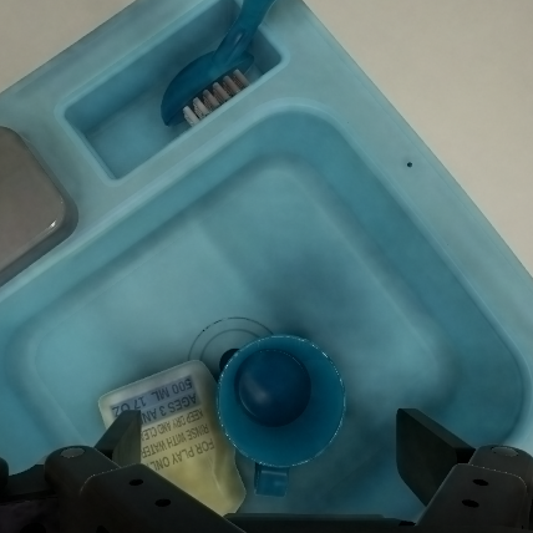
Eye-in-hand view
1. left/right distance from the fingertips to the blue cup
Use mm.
8 millimetres to the right
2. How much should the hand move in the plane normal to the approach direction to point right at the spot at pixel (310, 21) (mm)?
23 millimetres to the right, 163 millimetres up
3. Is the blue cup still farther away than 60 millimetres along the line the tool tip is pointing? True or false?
true
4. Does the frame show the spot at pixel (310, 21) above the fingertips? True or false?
true
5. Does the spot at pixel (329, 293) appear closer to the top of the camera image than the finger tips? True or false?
true
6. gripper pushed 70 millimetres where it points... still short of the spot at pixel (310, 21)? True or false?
false
